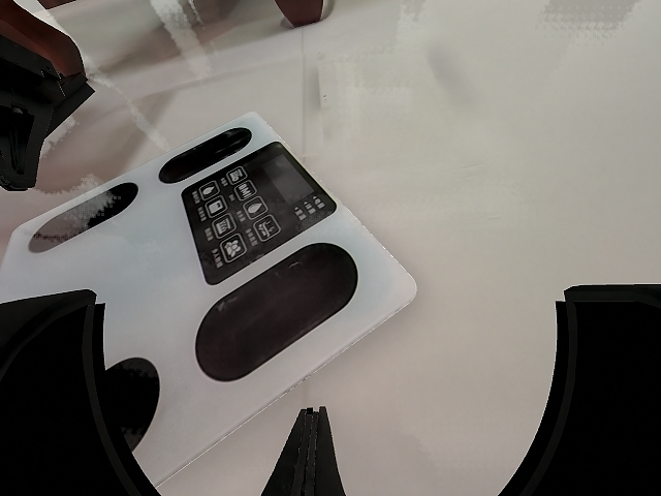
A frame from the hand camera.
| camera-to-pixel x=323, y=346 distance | 100 millimetres |
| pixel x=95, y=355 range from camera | 11 millimetres |
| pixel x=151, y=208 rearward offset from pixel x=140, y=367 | 66 millimetres |
